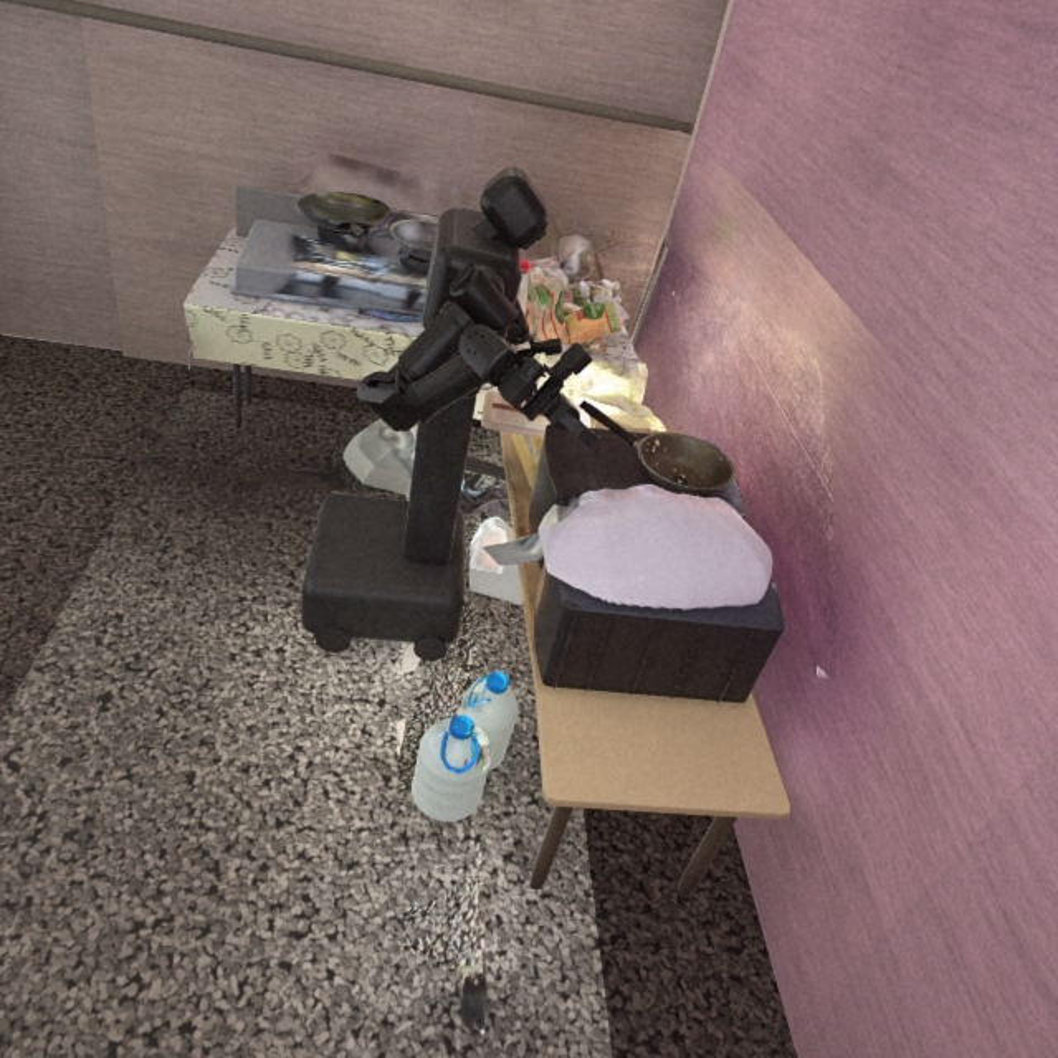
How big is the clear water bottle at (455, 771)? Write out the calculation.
Real span: about 17.1 cm
Opposite edges: (416, 762), (485, 779)
Apparent span = sqrt((485 - 416)^2 + (779 - 762)^2) = 71 px
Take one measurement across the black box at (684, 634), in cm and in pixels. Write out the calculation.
Real span: about 52.5 cm
Opposite edges: (534, 625), (778, 640)
Apparent span = sqrt((778 - 534)^2 + (640 - 625)^2) = 244 px
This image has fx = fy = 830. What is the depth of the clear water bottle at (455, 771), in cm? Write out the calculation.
Distance = focal length * real span / apparent span = 830 * 17.1 / 71 = 199.9 cm
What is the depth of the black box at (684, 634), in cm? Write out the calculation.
Distance = focal length * real span / apparent span = 830 * 52.5 / 244 = 178.6 cm
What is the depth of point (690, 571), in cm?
171.2
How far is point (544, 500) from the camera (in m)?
2.085
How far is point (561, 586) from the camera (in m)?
1.712
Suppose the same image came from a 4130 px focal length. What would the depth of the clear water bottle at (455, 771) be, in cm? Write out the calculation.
Distance = focal length * real span / apparent span = 4130 * 17.1 / 71 = 994.7 cm
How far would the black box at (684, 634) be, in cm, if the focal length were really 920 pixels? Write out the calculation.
Distance = focal length * real span / apparent span = 920 * 52.5 / 244 = 198.0 cm
